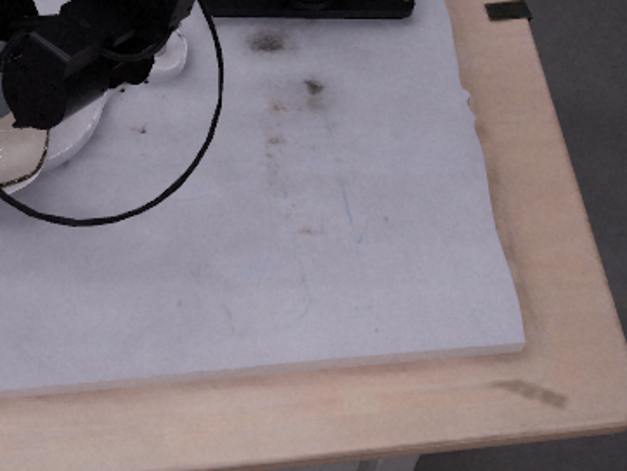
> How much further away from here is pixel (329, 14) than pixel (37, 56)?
Roughly 0.43 meters
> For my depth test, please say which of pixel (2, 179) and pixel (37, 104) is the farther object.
Pixel (2, 179)
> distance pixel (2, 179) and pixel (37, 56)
Roughly 0.28 meters
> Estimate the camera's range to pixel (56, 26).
Roughly 1.34 meters
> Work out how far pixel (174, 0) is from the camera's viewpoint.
Roughly 1.36 meters
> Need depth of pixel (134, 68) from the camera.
Roughly 1.41 meters
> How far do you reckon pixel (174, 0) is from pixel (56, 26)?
Roughly 0.09 meters
